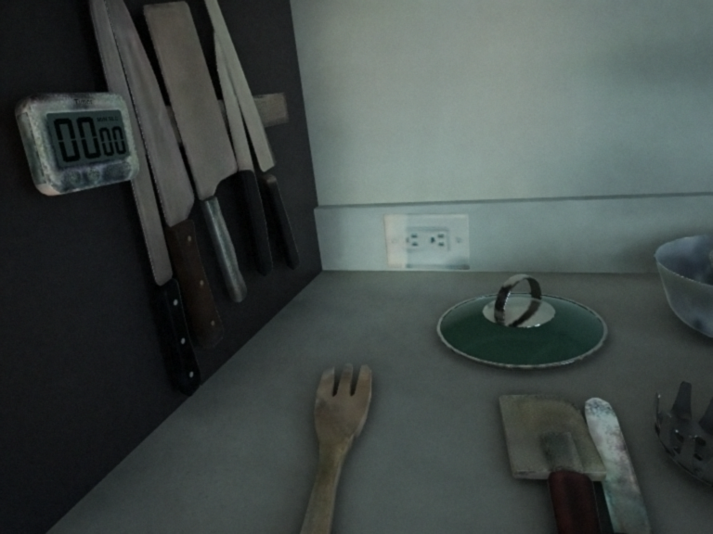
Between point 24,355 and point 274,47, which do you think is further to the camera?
point 274,47

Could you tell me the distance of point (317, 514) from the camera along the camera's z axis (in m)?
0.347

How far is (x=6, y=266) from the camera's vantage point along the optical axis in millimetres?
344

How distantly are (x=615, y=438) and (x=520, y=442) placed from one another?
0.233ft

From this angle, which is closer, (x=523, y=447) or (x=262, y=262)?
(x=523, y=447)

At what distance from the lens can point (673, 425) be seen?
38.4 centimetres

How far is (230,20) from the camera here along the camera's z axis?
1.901 ft

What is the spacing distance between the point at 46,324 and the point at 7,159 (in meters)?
0.115

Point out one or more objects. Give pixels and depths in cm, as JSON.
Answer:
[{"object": "white timer", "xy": [63, 152], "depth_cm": 33.8}, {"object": "bread knife", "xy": [165, 288], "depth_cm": 45.3}, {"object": "cleaver", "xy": [174, 31], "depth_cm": 46.7}, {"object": "scraper", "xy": [529, 421], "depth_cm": 41.6}, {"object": "kitchen knife", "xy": [242, 160], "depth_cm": 57.7}, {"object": "glass pot lid", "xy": [490, 326], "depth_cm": 54.4}]

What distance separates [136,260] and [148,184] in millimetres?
67

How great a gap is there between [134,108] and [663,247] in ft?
1.828

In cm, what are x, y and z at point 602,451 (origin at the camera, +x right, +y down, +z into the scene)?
(17.9, 13.5, 38.0)

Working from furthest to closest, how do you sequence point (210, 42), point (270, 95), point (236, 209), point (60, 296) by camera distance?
point (270, 95) → point (236, 209) → point (210, 42) → point (60, 296)

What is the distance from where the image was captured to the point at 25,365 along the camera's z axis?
358 mm

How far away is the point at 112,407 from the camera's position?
430 mm

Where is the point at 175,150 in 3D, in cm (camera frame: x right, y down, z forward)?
(-16.4, -10.5, 47.0)

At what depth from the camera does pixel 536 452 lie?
381 millimetres

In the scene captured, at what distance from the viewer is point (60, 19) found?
379mm
